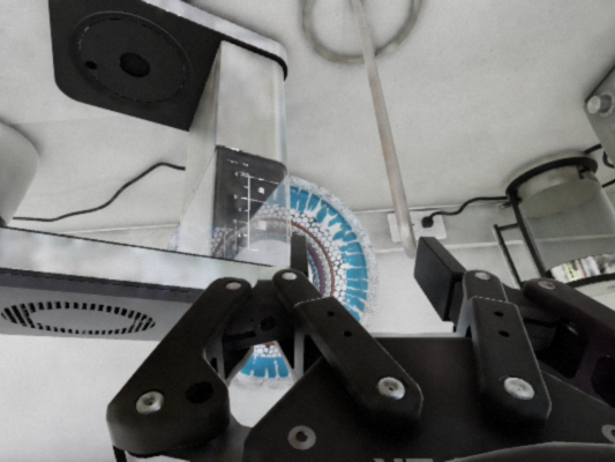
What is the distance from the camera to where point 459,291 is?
0.131 metres

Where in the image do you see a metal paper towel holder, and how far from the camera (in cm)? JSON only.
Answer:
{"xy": [399, 202], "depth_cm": 30.0}

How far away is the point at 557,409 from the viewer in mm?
78

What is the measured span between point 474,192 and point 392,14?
51.3 cm

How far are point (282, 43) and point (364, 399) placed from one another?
48.1cm

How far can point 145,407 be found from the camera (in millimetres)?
71

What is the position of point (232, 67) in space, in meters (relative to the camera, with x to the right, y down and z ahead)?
(-0.083, -0.181, 0.401)

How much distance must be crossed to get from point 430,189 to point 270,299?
2.499 feet

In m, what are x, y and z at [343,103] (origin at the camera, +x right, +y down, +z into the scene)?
(0.055, -0.198, 0.566)

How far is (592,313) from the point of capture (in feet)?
0.350

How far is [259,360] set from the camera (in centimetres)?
74.2

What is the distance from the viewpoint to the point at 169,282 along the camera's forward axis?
0.268 metres

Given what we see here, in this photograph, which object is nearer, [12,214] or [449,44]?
[449,44]

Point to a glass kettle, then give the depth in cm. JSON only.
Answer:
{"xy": [568, 239], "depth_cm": 67.2}

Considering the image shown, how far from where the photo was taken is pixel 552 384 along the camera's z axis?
0.085 m

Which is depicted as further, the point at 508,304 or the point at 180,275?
the point at 180,275

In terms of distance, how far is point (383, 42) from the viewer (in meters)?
0.476

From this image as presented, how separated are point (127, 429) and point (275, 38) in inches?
18.95

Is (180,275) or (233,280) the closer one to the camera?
(233,280)
